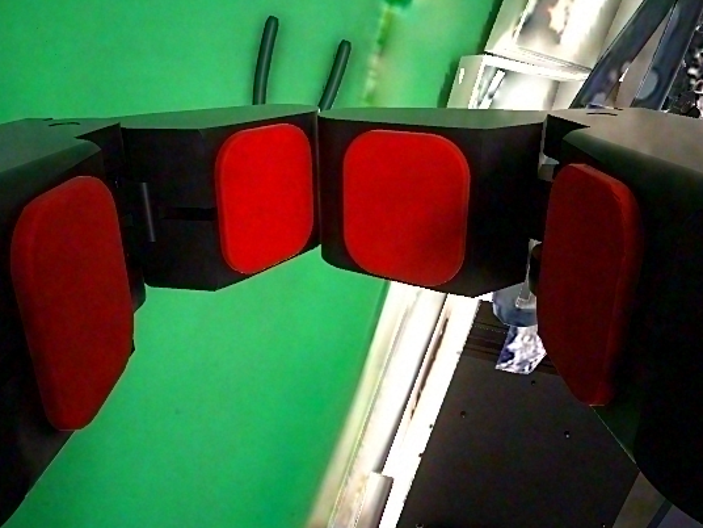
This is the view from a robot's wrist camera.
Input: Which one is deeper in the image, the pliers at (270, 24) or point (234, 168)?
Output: The pliers at (270, 24)
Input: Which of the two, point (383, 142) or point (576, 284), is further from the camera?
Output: Point (383, 142)
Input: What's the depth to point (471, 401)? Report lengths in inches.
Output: Roughly 32.8 inches
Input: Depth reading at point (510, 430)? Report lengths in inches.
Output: Roughly 34.0 inches
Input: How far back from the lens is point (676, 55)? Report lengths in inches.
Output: Roughly 12.2 inches
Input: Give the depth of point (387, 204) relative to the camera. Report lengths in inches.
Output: Roughly 4.6 inches
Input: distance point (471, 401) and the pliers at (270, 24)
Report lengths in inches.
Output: Roughly 26.8 inches
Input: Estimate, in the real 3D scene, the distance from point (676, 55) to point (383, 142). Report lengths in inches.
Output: Roughly 11.4 inches
